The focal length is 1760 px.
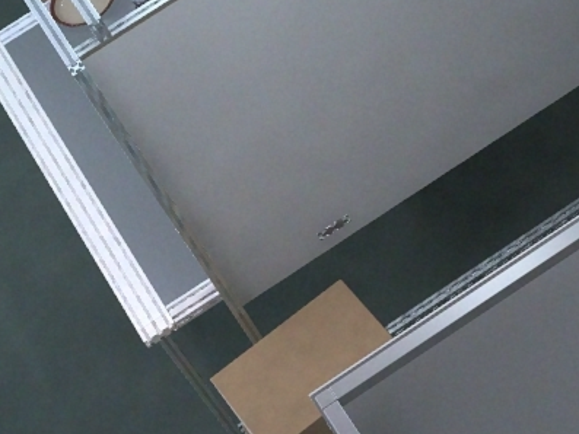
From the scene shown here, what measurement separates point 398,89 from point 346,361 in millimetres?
659

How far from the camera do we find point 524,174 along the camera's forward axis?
524.7cm

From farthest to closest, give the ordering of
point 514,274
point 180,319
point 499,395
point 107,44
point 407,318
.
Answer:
point 407,318 > point 180,319 > point 107,44 > point 499,395 > point 514,274

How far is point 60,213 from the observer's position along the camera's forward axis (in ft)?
18.80

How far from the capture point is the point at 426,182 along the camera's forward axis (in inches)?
175.42

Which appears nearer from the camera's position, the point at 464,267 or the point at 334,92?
the point at 334,92

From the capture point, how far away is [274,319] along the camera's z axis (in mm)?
5239

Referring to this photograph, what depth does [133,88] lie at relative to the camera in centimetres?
376.0

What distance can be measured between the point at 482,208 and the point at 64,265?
1.35 meters

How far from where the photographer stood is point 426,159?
4.39 m

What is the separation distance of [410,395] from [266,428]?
108.7 centimetres

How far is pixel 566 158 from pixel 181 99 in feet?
5.72

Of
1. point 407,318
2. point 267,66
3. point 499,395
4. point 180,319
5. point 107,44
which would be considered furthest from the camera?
point 407,318

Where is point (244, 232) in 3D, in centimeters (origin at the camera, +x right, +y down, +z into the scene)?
(-10.9, 3.7, 424.8)

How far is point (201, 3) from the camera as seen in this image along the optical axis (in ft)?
12.11

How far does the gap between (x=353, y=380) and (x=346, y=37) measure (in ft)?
4.04

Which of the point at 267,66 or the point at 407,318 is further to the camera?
the point at 407,318

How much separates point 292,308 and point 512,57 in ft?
4.21

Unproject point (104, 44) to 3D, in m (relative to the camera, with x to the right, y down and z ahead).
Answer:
(-0.383, -0.358, 3.659)

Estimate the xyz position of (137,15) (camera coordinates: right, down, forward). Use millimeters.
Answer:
(-315, -420, 3676)

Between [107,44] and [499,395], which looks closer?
[499,395]

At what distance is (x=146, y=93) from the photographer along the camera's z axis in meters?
3.79

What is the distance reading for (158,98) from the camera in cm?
381.5
